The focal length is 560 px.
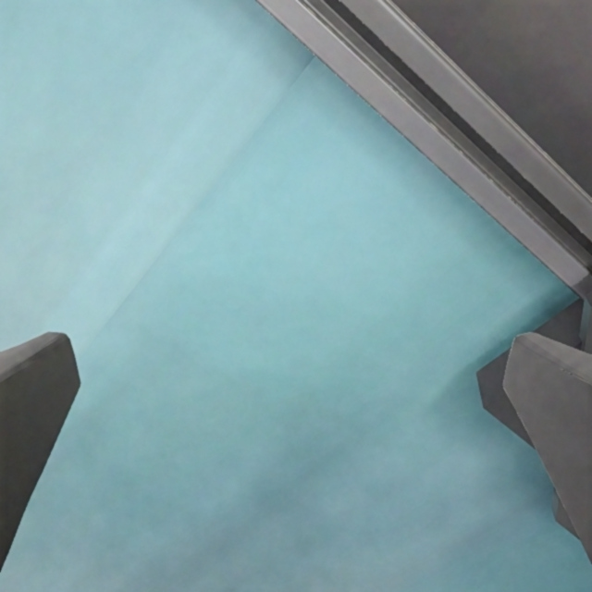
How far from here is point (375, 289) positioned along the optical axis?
0.606 ft

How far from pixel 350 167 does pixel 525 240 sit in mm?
53

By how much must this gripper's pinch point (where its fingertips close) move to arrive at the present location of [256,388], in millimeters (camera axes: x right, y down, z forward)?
(-15, 26, 129)

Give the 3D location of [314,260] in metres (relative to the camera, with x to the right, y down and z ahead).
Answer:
(0.006, -0.012, 0.182)

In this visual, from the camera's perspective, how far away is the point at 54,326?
21.3 centimetres

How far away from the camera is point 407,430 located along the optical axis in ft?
0.701

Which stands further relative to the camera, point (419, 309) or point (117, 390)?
point (117, 390)

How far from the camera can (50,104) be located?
169mm

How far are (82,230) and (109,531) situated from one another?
0.162 m

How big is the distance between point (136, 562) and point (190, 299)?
0.545 ft

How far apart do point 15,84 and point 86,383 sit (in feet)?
0.374

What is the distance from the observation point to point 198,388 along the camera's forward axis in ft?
0.715

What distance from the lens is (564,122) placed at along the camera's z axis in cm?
15.6

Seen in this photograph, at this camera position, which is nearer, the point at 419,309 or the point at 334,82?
the point at 334,82

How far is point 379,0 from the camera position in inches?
5.13

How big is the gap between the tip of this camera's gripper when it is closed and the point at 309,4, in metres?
0.097

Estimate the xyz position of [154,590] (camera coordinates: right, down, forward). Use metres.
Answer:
(-0.074, 0.155, 0.295)

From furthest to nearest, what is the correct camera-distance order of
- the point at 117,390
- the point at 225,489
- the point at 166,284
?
the point at 225,489, the point at 117,390, the point at 166,284

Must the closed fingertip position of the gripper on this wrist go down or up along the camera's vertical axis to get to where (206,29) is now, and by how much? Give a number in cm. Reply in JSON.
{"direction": "up", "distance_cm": 8.0}

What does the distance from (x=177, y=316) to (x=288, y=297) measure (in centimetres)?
4.2

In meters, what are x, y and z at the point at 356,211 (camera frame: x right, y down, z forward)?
(0.019, -0.026, 0.171)

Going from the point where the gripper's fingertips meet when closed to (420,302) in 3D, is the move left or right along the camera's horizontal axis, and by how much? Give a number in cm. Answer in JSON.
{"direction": "right", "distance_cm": 4.1}

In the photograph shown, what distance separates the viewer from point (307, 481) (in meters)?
0.236

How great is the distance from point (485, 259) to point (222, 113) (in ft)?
0.296

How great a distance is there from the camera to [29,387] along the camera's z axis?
0.251 ft

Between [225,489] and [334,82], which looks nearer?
[334,82]

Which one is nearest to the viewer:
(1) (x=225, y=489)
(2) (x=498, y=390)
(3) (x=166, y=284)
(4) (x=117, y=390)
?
(2) (x=498, y=390)
